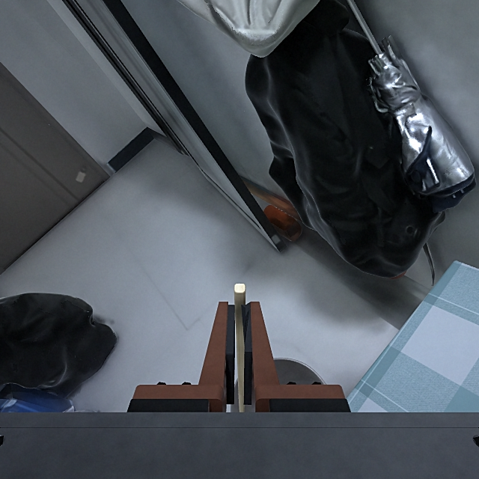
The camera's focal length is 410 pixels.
From the wrist camera, does the silver umbrella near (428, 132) show up left or right of the gripper? right
Q: in the gripper's own frame, how should the end effector translate to align with the black bag near (327, 129)? right: 113 mm, up: 47 mm
Please report the up or down distance, in the wrist camera image, between the gripper's pointing line and the silver umbrella. up: 44 mm
How far ahead along the tool axis is the silver umbrella from the TCP? approximately 368 mm
How far must the jaws travel forward to reach the level of the black bag near (327, 129)? approximately 374 mm
